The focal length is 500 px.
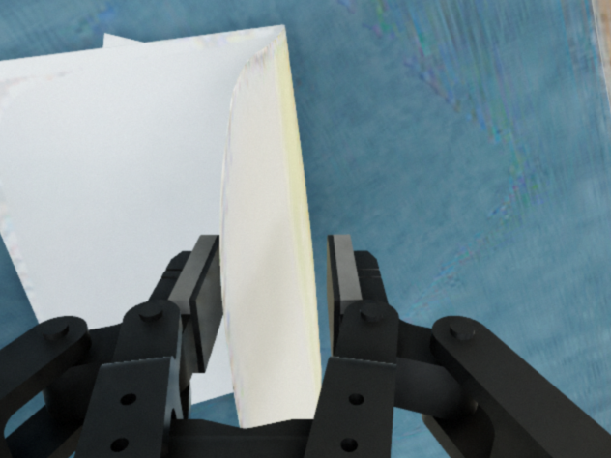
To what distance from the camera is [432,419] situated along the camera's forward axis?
10.8 cm

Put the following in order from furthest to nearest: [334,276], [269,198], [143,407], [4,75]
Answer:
[4,75] > [269,198] > [334,276] > [143,407]

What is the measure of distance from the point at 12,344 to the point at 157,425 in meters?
0.045

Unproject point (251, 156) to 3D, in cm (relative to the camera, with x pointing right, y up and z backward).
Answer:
(-1.6, 2.2, -15.1)

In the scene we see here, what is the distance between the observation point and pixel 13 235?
23.9 cm

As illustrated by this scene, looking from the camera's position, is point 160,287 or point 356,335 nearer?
point 356,335

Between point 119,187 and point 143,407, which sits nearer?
point 143,407

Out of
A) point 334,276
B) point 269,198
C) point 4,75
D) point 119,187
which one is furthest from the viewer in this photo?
point 119,187

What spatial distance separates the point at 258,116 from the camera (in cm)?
15.8

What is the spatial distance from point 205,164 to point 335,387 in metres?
0.184

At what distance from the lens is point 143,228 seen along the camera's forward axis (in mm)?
254

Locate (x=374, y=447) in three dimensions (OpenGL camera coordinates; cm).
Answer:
(1.0, -3.1, -7.2)

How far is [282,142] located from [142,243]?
0.101m

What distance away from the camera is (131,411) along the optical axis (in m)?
0.079

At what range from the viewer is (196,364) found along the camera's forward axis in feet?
0.410

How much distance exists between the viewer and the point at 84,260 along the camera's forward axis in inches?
9.98

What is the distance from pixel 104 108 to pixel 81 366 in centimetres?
15.4

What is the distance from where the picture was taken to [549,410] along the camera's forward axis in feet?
0.275

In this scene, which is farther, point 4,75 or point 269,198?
point 4,75

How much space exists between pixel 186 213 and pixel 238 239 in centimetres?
12.5

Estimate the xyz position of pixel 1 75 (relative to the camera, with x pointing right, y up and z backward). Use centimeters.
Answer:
(-12.6, 6.4, -21.0)

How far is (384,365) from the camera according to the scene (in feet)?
0.286

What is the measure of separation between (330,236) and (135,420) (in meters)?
0.081
